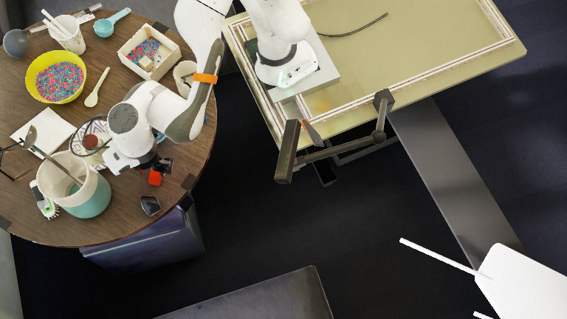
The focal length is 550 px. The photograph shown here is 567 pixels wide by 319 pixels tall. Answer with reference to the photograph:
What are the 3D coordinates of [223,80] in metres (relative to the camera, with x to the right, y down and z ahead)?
(-0.312, -0.408, 2.833)

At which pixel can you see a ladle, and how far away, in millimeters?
(31, 135), 1311 millimeters

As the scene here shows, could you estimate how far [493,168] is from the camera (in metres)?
2.700

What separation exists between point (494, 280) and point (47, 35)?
1831 mm

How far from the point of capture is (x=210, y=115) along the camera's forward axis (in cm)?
163.8

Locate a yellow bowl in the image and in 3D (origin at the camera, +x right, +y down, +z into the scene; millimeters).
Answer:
(47, 59), at (-706, -299, 1636)

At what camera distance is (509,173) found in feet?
8.838

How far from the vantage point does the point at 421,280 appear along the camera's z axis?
8.227 ft

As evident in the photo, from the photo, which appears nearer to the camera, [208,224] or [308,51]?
[308,51]

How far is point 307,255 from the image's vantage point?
2.535 m

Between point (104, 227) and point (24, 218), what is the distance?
224 mm

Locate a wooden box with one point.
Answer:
(170,59)

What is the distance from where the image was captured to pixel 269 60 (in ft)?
5.872

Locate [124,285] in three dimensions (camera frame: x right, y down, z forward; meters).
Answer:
(-0.720, 0.570, 2.473)

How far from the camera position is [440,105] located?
110.63 inches

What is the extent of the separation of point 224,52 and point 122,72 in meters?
0.939

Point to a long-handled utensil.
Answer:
(16, 45)

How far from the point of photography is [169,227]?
6.404ft

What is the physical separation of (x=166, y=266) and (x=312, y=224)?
70.3 centimetres

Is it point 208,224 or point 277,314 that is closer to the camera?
point 277,314

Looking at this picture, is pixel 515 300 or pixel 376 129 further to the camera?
pixel 515 300
